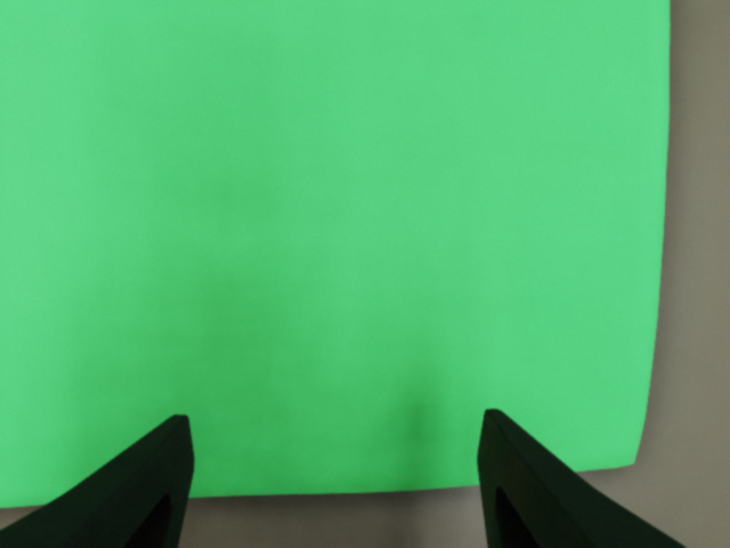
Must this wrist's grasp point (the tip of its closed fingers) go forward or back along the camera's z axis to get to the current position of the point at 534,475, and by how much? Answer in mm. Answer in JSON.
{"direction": "back", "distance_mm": 32}

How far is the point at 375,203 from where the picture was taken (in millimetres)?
158

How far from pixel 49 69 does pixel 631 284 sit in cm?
17.2

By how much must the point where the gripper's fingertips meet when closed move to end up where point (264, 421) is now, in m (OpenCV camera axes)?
(-0.022, 0.009, 0.043)

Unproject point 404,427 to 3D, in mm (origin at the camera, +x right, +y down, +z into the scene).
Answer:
(11, 43, 157)

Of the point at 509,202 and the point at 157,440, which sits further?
the point at 509,202

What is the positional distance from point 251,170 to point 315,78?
0.032 m

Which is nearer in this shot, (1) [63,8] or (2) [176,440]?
(2) [176,440]

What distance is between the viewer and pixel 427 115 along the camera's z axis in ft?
0.520

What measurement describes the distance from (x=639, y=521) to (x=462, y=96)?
120 millimetres

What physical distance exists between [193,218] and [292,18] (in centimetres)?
6.3

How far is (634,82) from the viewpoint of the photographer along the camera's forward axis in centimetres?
15.8

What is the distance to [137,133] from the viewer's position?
15.9 centimetres

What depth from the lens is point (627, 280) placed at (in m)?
0.157

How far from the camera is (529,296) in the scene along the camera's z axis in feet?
0.514

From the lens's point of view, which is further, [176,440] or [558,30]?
[558,30]

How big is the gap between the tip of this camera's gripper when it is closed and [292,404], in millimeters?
45

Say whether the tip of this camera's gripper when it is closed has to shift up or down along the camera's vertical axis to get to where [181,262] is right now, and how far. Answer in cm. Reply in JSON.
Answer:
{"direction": "up", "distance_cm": 3.6}

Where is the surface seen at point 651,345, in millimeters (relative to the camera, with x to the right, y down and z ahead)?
(81, 20, 159)

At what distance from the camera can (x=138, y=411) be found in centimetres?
15.9

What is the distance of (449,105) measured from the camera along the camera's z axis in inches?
6.24

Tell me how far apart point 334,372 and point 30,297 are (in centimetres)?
8.9

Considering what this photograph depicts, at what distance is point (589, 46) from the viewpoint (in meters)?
0.159

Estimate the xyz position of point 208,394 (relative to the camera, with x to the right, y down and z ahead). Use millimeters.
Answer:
(-44, 34, 159)

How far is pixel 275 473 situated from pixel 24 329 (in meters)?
0.082
